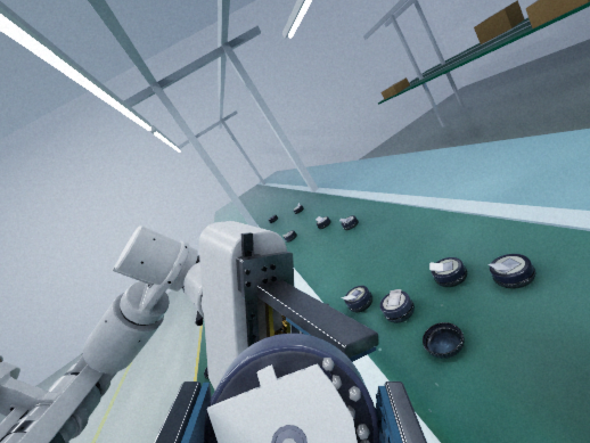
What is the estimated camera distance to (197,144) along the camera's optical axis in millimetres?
1514

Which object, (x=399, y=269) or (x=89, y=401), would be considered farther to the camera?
(x=399, y=269)

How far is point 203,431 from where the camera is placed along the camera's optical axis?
0.092 meters

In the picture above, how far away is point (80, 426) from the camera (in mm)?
424

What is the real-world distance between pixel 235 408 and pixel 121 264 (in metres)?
0.316

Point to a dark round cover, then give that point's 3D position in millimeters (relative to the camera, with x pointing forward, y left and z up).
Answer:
(442, 347), at (416, -206, -175)

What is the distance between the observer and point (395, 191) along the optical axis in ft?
3.274

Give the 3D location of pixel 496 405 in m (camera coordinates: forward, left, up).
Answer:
(0.324, -0.217, -0.199)

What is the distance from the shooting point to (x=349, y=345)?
0.405 ft

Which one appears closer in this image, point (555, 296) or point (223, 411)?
point (223, 411)

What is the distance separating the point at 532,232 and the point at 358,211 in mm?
589

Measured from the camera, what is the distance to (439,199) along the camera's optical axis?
2.537 feet

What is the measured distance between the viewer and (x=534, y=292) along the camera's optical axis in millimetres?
406

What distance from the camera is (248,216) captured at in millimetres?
1630

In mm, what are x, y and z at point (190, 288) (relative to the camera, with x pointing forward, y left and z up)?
(333, 114, -73)

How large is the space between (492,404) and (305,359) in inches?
13.86

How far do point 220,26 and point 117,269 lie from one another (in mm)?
1340

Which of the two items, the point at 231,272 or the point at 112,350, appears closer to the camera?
the point at 231,272
